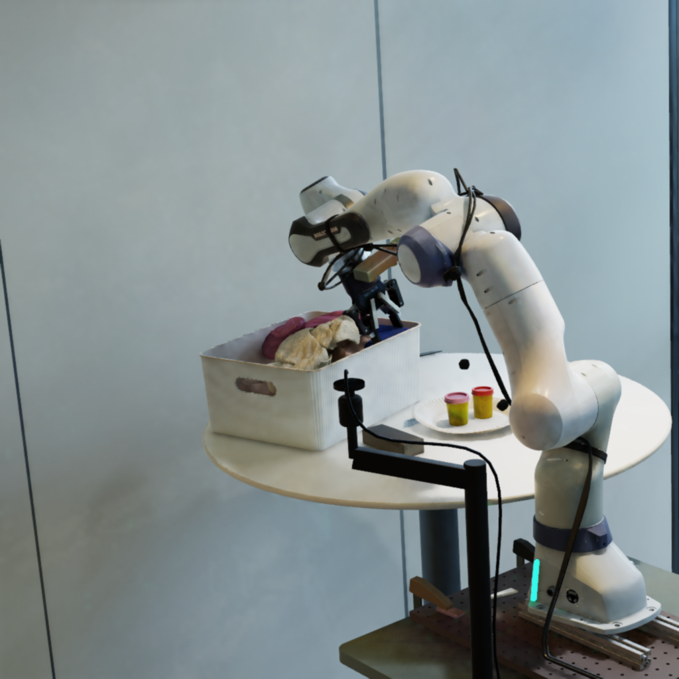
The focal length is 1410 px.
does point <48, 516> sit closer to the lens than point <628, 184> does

yes

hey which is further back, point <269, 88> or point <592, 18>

point <592, 18>

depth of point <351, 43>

10.9 ft

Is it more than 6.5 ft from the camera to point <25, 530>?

yes

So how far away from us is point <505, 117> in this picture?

11.9 ft

